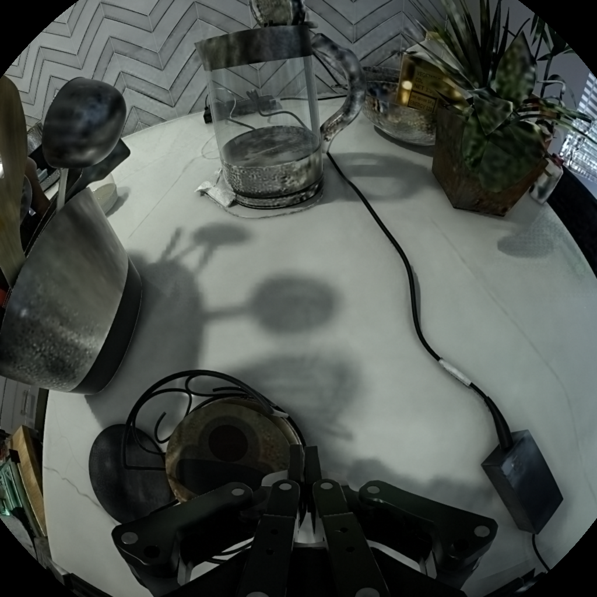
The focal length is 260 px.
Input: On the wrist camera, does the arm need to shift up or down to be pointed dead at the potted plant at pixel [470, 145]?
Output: Up
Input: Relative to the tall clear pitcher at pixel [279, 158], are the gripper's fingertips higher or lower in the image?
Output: Lower
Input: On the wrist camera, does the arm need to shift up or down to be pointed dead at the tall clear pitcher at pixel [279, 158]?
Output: Up
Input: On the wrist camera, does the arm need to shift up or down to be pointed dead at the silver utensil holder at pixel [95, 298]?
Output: Up
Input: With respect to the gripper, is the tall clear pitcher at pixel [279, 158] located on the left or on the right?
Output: Left
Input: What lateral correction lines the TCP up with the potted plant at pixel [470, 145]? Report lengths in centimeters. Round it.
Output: 19 centimeters right
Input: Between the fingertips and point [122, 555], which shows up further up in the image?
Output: The fingertips
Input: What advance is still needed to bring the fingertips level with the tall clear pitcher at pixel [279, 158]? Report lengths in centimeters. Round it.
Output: 13 centimeters
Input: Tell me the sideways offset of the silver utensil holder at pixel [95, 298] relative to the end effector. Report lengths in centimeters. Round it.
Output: 19 centimeters left
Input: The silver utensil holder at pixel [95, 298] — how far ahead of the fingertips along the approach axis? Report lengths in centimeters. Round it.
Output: 5 centimeters
